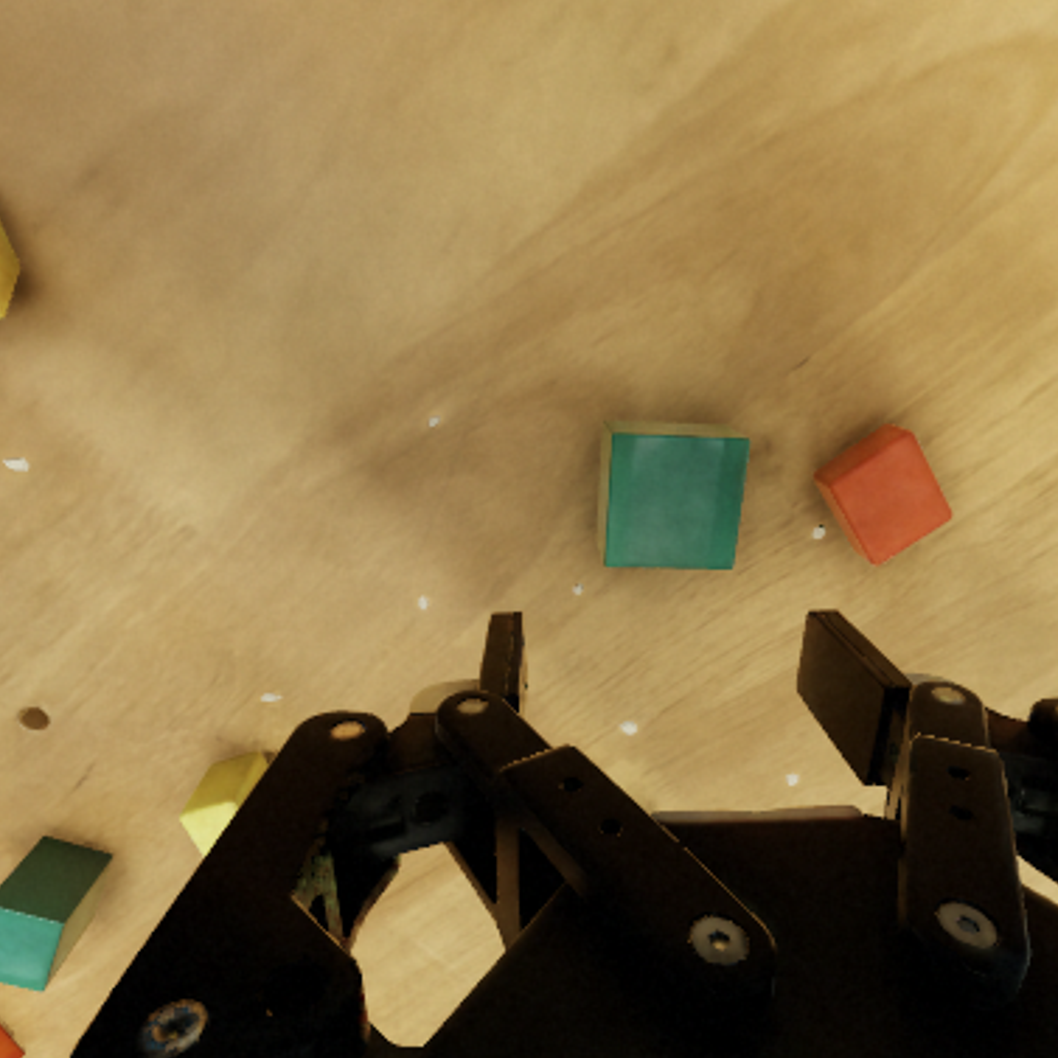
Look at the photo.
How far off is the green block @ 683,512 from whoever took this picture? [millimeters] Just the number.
201
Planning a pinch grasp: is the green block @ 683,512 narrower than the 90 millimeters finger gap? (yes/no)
Yes
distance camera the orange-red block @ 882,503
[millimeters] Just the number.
215
